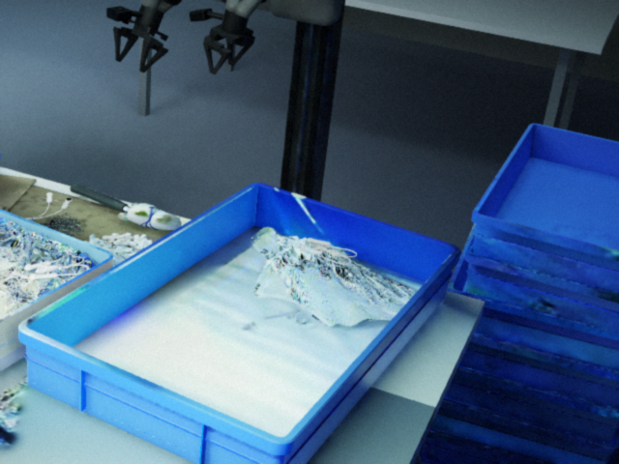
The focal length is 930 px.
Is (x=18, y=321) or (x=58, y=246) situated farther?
(x=58, y=246)

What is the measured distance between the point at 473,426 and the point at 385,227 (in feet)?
1.973

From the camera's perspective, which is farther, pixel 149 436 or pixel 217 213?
pixel 217 213

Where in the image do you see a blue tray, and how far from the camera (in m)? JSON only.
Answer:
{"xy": [121, 359], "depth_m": 1.307}

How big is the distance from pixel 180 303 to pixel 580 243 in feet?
2.446

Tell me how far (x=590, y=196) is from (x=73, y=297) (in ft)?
4.283

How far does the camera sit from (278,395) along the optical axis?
127.4cm

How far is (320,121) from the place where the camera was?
257.1 centimetres

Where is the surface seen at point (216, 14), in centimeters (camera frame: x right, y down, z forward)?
(-21.7, -50.5, 217.0)

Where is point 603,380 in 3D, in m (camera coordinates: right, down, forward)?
(0.577, 0.292, 1.834)

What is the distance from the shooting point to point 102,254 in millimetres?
1438

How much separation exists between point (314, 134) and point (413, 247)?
104.1 centimetres

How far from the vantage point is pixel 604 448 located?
188.0 cm

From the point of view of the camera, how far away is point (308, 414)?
1110mm

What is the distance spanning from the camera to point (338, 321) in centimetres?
144.5

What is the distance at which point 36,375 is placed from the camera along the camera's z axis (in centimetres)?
122.7

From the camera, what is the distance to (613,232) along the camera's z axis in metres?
1.974

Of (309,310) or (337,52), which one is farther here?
(337,52)
